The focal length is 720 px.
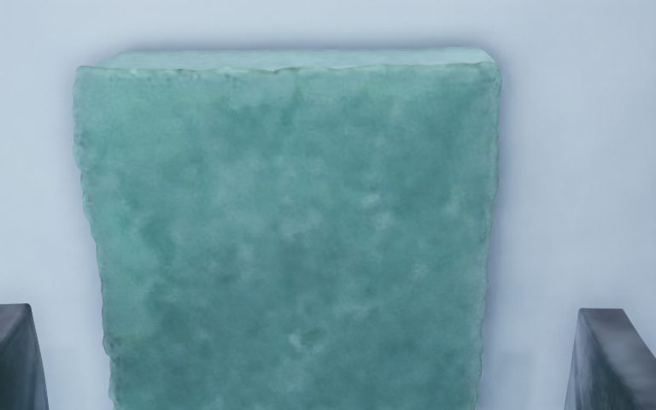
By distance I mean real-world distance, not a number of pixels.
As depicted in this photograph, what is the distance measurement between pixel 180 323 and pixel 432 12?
63 mm

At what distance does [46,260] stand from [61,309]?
0.010 metres

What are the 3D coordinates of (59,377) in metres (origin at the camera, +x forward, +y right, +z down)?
(0.140, -0.052, 0.034)

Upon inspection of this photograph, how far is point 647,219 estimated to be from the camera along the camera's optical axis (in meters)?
0.128

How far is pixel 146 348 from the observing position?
0.382ft

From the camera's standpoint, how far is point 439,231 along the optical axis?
0.109m

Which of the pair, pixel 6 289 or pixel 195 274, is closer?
pixel 195 274

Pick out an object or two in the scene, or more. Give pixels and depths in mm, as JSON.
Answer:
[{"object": "green sponge", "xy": [241, 235], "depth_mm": 108}]

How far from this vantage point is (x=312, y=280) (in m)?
0.112

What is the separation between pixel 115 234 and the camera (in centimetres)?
10.9

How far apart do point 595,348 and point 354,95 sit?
0.156 ft

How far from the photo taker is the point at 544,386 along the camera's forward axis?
5.57 inches

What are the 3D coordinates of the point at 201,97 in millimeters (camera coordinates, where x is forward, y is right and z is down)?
(100, -17, -15)

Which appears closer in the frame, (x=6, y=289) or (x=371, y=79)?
(x=371, y=79)

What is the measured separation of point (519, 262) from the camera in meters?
0.131

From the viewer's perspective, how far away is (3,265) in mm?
131

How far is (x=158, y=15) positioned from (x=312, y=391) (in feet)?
0.215

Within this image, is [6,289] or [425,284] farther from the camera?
[6,289]
